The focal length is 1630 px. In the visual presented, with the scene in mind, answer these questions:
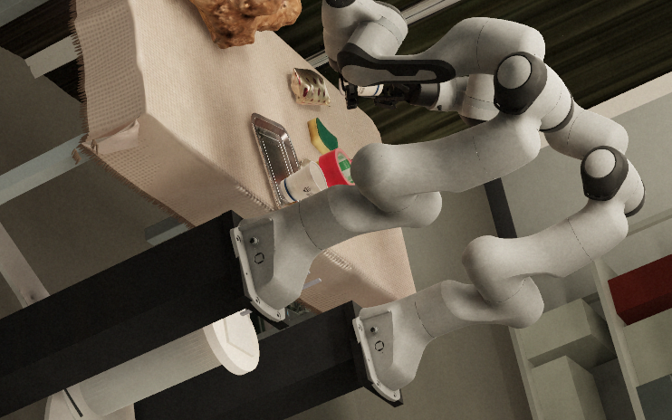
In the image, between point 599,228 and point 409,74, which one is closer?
point 409,74

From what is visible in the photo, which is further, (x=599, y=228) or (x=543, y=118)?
(x=599, y=228)

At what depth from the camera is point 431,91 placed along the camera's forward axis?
3776 mm

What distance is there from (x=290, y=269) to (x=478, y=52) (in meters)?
0.562

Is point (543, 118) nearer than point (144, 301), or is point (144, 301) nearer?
point (543, 118)

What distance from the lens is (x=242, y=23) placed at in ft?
11.724

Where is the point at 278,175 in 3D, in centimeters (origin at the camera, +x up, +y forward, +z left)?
(7.8, 362.6, 12.8)

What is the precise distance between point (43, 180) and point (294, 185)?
0.557m

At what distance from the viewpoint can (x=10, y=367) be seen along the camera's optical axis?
3422 millimetres

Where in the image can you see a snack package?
(317,91)

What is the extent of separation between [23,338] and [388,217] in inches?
33.18

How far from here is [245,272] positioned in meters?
3.203

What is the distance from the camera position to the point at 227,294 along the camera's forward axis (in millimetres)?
3293

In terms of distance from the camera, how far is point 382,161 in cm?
308.3

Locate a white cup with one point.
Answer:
(307, 179)

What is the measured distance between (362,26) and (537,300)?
29.45 inches

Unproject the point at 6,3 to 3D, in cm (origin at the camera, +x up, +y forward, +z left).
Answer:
(45.9, 360.8, 73.1)

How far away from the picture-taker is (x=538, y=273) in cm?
350.7

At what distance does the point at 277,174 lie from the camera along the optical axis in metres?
3.623
